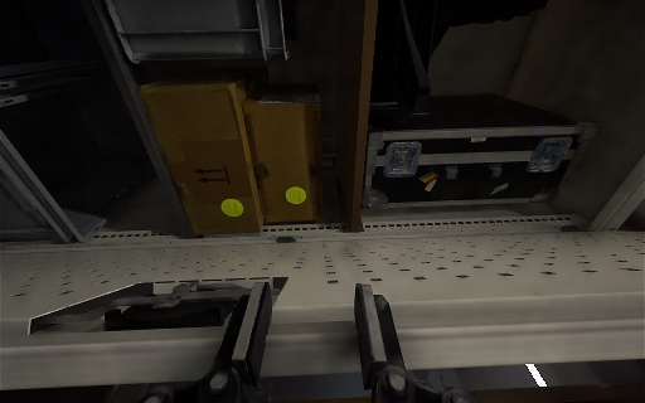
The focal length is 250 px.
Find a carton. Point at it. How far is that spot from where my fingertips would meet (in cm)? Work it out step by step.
Where the fingertips would meet: pixel (313, 290), depth ≈ 12.6 cm
Carton: pixel (286, 171), depth ≈ 69.8 cm
Forward = object depth - fingertip depth = 69.8 - 12.6 = 57.2 cm
Right of the fingertips ≈ -9.7 cm
Down from the fingertips ≈ -12.9 cm
Distance = √(forward² + right² + down²) = √(57.2² + (-9.7)² + (-12.9)²) = 59.4 cm
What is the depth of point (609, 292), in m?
0.159
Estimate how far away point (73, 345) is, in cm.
11.3
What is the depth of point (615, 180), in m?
0.724
